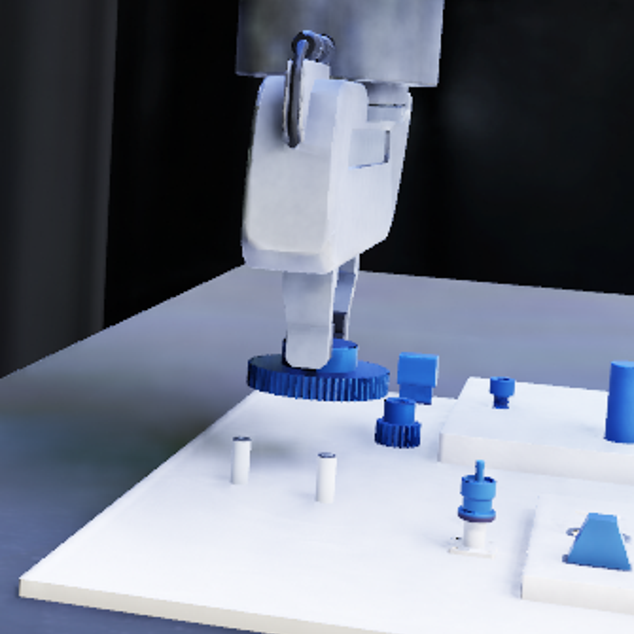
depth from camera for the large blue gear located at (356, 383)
Approx. 0.668m.

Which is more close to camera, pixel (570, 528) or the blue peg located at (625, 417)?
Pixel (570, 528).

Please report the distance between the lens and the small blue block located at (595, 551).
Approx. 0.557m.

